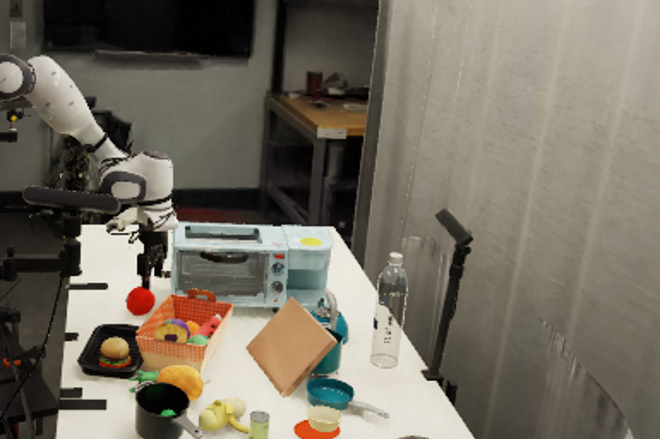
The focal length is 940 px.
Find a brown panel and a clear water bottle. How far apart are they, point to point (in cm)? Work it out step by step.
Brown panel: pixel (285, 350), depth ≈ 230.3 cm
Clear water bottle: pixel (383, 342), depth ≈ 234.2 cm
Difference in the image plane ≈ 24.6 cm
Depth difference = 234.2 - 230.3 = 3.9 cm
Straight-line distance = sqrt(difference in the image plane^2 + depth difference^2) = sqrt(24.6^2 + 3.9^2) = 24.9 cm
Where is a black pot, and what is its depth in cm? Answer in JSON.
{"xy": [168, 395], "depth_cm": 205.9}
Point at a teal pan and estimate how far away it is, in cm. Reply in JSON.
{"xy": [345, 393], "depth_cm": 223.1}
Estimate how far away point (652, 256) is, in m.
2.24
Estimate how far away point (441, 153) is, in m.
3.32
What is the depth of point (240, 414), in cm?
207.7
